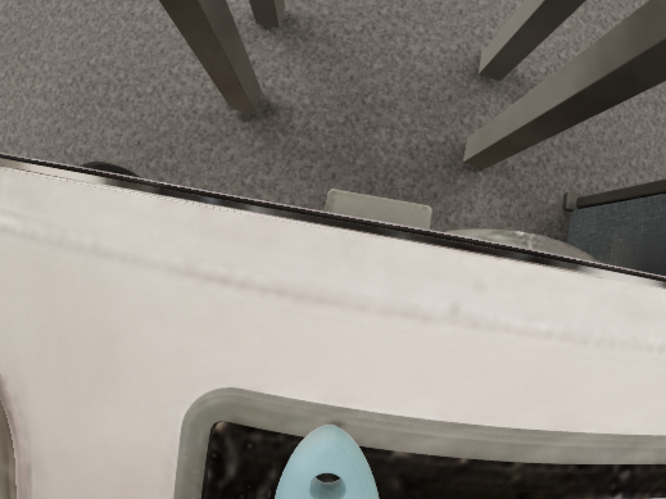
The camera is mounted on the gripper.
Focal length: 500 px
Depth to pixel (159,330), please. ~0.123 meters
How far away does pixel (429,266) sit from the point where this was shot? ~0.123 meters
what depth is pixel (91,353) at ~0.123 meters
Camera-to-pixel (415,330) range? ~0.123 meters
